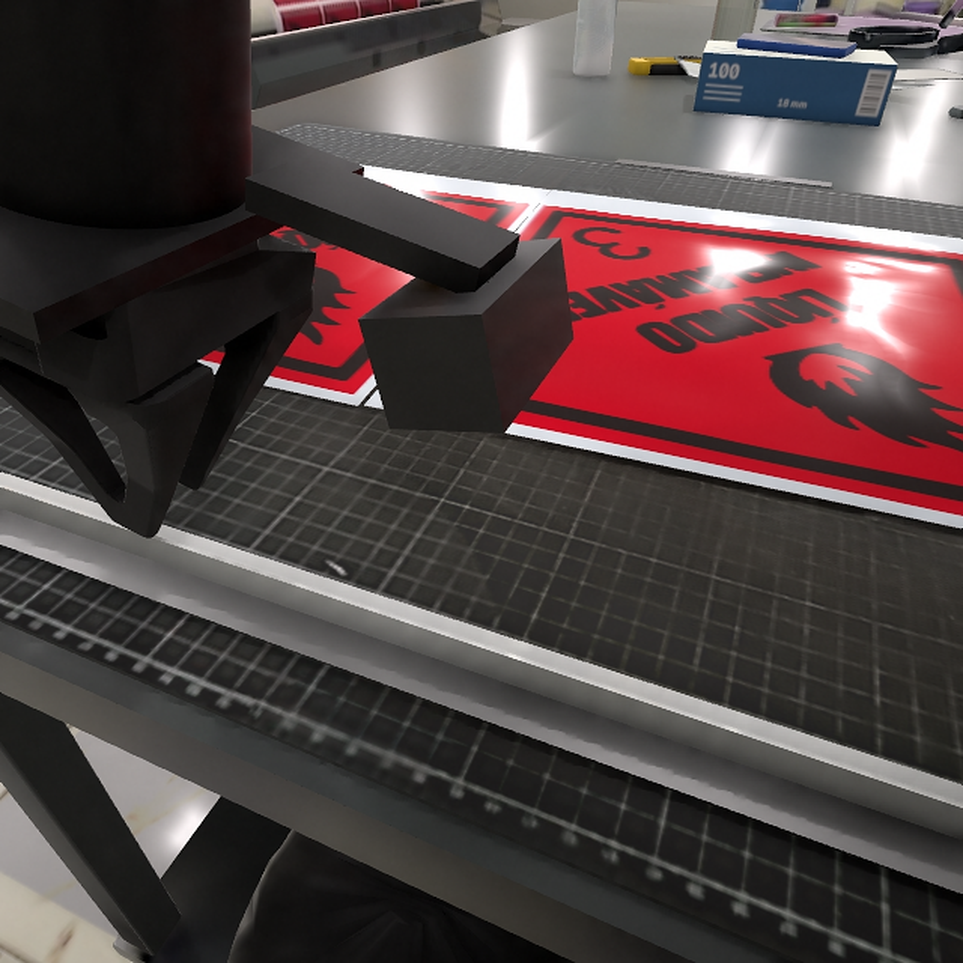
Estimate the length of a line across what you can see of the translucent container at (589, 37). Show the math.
Real size ~ 5.0 cm
Edge pixels: (576, 36), (613, 39)
Apparent size = sqrt((613 - 576)**2 + (39 - 36)**2) = 37 px
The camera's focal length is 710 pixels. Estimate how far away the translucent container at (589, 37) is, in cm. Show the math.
Distance = focal length * real size / apparent size = 710 * 5.0 / 37 = 95.9 cm
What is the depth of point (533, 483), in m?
0.278
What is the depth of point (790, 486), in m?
0.275
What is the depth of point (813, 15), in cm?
147.2
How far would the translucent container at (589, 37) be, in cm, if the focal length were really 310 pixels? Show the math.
Distance = focal length * real size / apparent size = 310 * 5.0 / 37 = 41.9 cm
